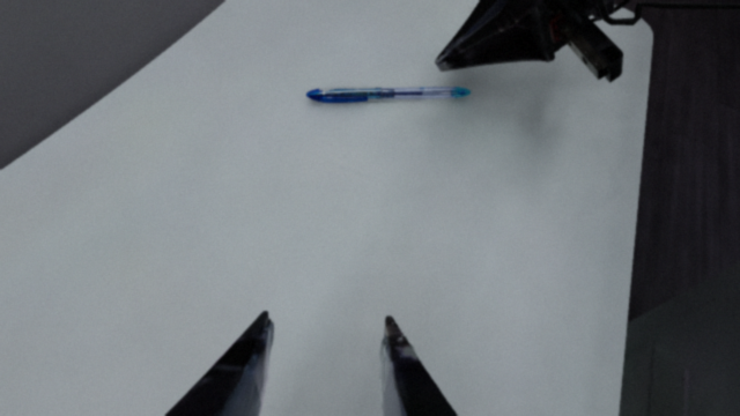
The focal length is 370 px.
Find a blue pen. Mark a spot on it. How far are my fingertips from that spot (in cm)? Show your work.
Where the fingertips would meet: pixel (328, 329), depth ≈ 10.8 cm
Blue pen: pixel (400, 93), depth ≈ 33.3 cm
Forward = object depth - fingertip depth = 33.3 - 10.8 = 22.5 cm
Right of the fingertips ≈ 3.9 cm
Down from the fingertips ≈ -13.8 cm
Total distance = √(forward² + right² + down²) = √(22.5² + 3.9² + (-13.8)²) = 26.7 cm
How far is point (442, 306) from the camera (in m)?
0.242
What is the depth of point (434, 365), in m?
0.223
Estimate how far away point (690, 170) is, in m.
1.215
